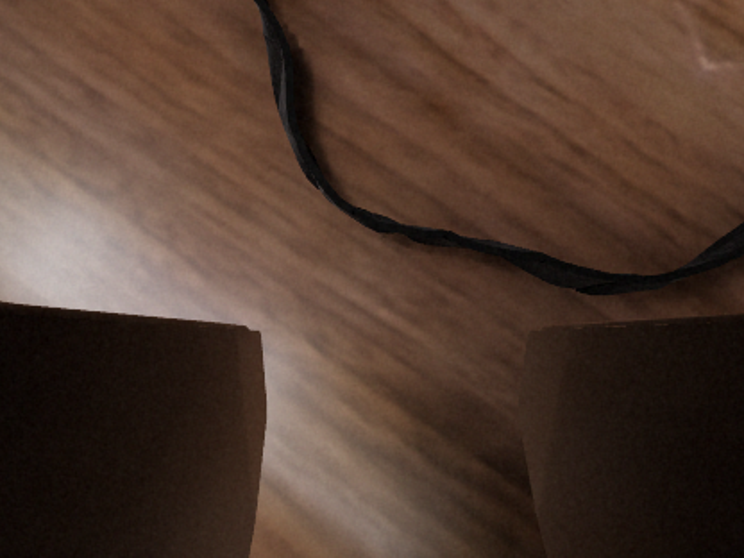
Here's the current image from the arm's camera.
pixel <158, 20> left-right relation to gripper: Left
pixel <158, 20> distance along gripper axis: 9.0 cm
